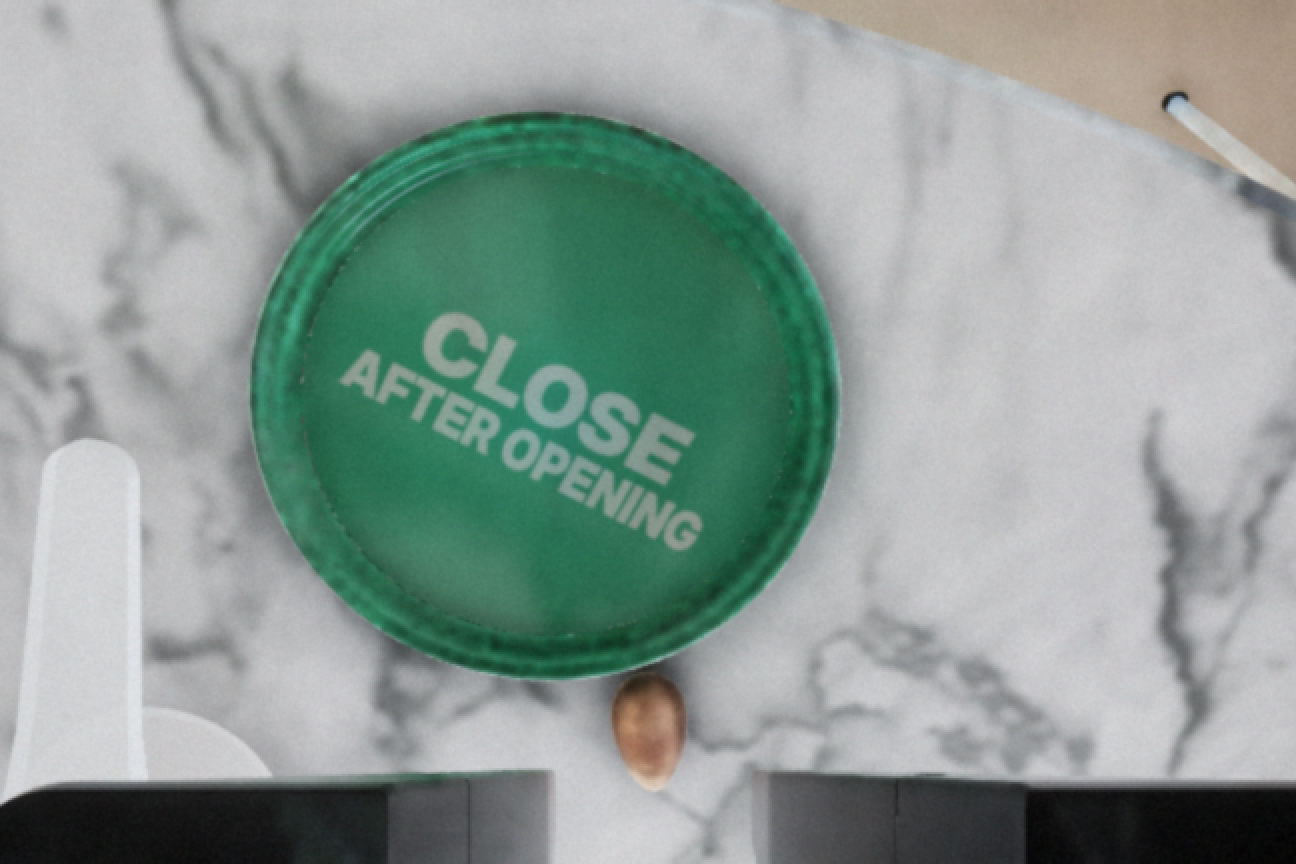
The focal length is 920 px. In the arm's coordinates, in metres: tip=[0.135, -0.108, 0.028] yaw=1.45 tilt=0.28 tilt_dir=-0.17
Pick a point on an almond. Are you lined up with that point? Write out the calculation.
Almond: pixel (643, 723)
Spot straight below the gripper: (649, 718)
Offset right in the picture ≈ -0.001 m
Offset up in the picture ≈ -0.001 m
Picture right, in the arm's axes = (cos(yaw), sin(yaw)) = (cos(1.45), sin(1.45)) = (0.121, 0.993)
Picture up, in the arm's axes = (-sin(yaw), cos(yaw)) = (-0.993, 0.121)
Move = offset right * picture right + offset up * picture up = -0.001 * (0.121, 0.993) + (-0.001) * (-0.993, 0.121) = (0.001, -0.001) m
Target = tip + move = (0.135, -0.108) + (0.001, -0.001) = (0.136, -0.109) m
Distance to move = sqrt(0.001^2 + (-0.001)^2) = 0.001 m
Lined up (within 0.02 m)? 0.001 < 0.02, so yes
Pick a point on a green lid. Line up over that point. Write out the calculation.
Green lid: pixel (627, 395)
Spot straight below the gripper: (649, 718)
Offset right in the picture ≈ -0.004 m
Offset up in the picture ≈ 0.053 m
Picture right, in the arm's axes = (cos(yaw), sin(yaw)) = (cos(1.45), sin(1.45)) = (0.121, 0.993)
Picture up, in the arm's axes = (-sin(yaw), cos(yaw)) = (-0.993, 0.121)
Move = offset right * picture right + offset up * picture up = -0.004 * (0.121, 0.993) + 0.053 * (-0.993, 0.121) = (-0.053, 0.002) m
Target = tip + move = (0.135, -0.108) + (-0.053, 0.002) = (0.082, -0.106) m
Distance to move = sqrt((-0.053)^2 + 0.002^2) = 0.053 m
Lined up before the move (within 0.02 m)? 0.053 >= 0.02, so no
